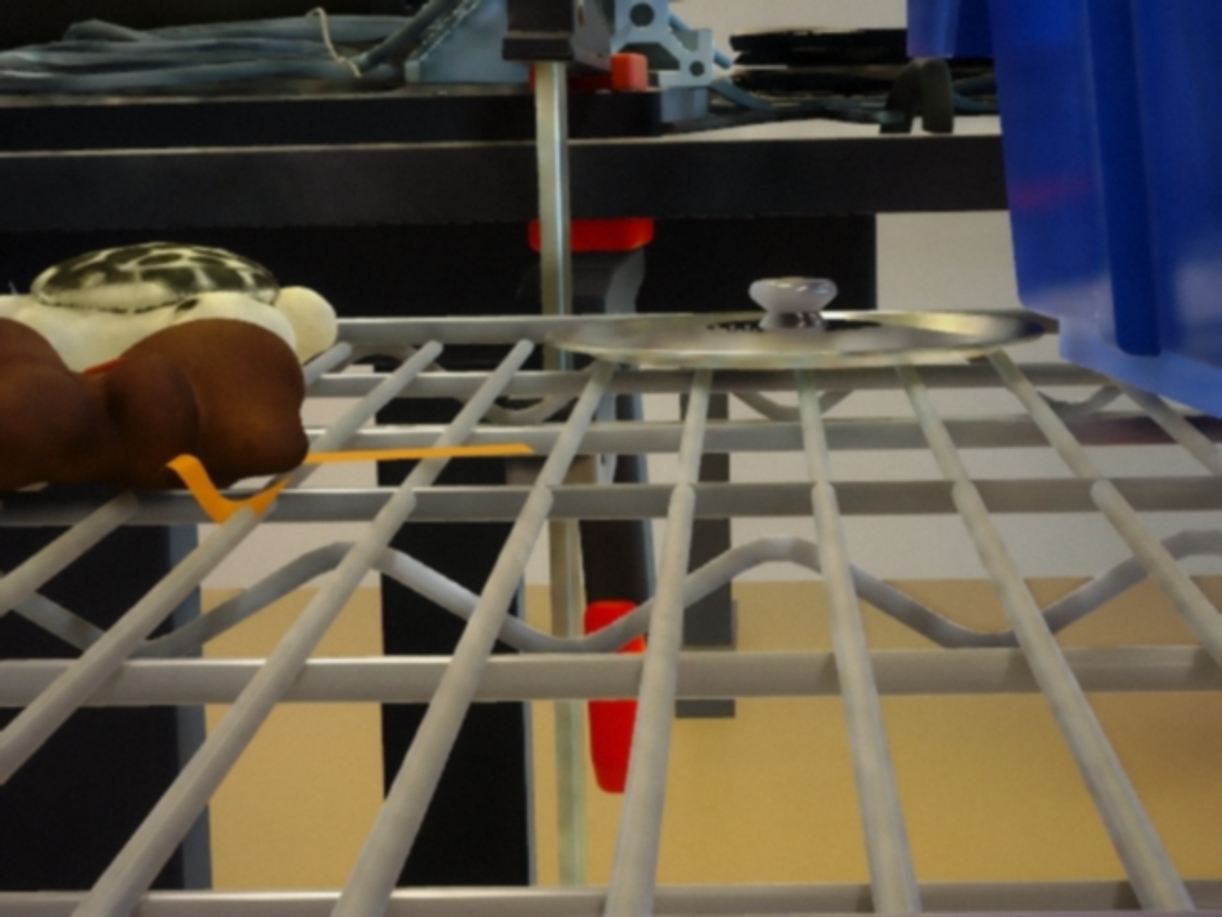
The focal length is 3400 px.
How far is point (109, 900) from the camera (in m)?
0.26
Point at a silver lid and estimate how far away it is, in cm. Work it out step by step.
Pixel: (737, 335)
Edges: (599, 322), (1029, 322)
Size in pixels = 1029 - 599 = 430 px
Actual size ≈ 8.8 cm
Distance = focal length · actual size / size in pixels = 3400 · 8.8 / 430 = 69.6 cm
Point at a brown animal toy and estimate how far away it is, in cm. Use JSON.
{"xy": [167, 392], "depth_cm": 47.4}
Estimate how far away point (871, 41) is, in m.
1.13
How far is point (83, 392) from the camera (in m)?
0.47
